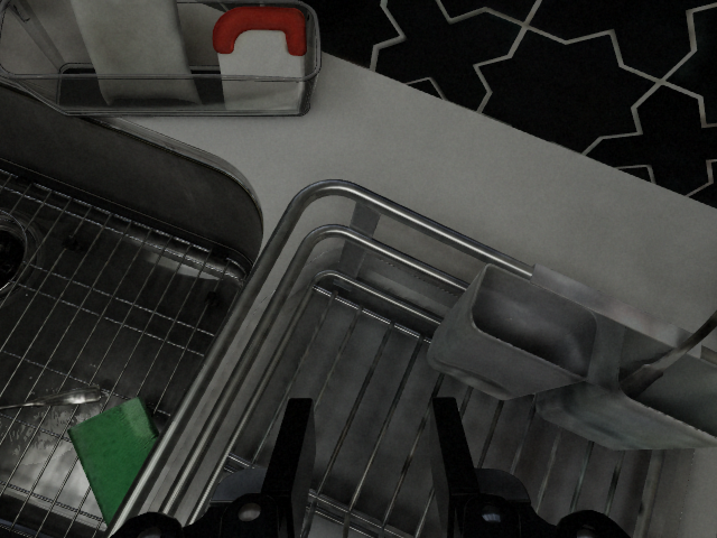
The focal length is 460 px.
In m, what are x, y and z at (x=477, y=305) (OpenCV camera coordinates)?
(0.075, 0.023, 0.285)

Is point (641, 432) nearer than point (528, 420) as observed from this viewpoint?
Yes

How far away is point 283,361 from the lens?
349 millimetres

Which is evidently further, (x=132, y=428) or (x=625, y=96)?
(x=132, y=428)

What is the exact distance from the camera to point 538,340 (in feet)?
0.950

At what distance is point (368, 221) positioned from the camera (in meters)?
0.276

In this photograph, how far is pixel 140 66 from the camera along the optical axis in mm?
368

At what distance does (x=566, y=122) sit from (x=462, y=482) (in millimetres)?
377

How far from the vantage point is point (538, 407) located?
1.029 feet

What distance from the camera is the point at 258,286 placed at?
23.6 centimetres

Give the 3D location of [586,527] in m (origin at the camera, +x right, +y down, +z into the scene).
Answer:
(0.047, 0.053, 0.092)

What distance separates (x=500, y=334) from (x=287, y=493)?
22.4cm

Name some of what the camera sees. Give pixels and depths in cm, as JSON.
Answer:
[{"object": "utensil holder", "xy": [521, 341], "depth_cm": 29.8}, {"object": "sink bottom grid", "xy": [19, 330], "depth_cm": 56.9}, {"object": "metal dish rack", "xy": [154, 464], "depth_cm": 20.8}]

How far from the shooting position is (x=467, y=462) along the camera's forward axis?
11.3 centimetres

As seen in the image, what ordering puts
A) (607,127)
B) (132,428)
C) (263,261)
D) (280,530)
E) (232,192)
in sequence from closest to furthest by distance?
1. (280,530)
2. (263,261)
3. (607,127)
4. (232,192)
5. (132,428)

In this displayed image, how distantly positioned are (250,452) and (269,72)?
0.300 metres

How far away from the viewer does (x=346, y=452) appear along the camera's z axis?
335 mm

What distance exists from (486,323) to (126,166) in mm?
392
